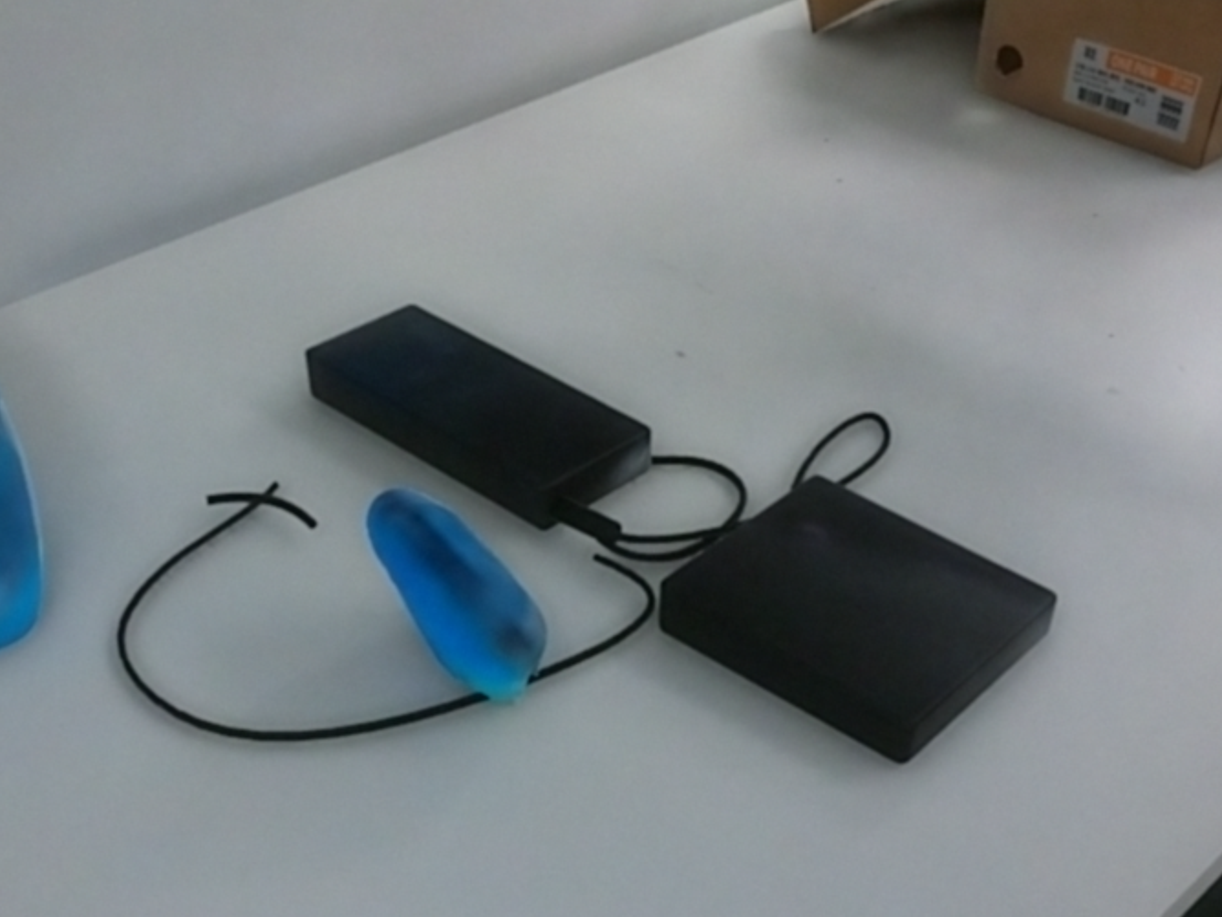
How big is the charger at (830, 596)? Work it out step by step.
Actual size ≈ 14.9 cm
Opposite edges: (723, 536), (990, 686)
Size in the image = √((990 − 723)² + (686 − 536)²) = 306 px
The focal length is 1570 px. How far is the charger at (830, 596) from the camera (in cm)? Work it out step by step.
Distance from the camera = focal length × actual size / size in the image = 1570 × 14.9 / 306 = 76.4 cm
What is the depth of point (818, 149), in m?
1.202
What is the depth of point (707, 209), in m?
1.129
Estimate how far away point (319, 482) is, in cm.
88.3
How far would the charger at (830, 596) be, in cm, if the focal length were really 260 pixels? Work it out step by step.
Distance from the camera = focal length × actual size / size in the image = 260 × 14.9 / 306 = 12.7 cm
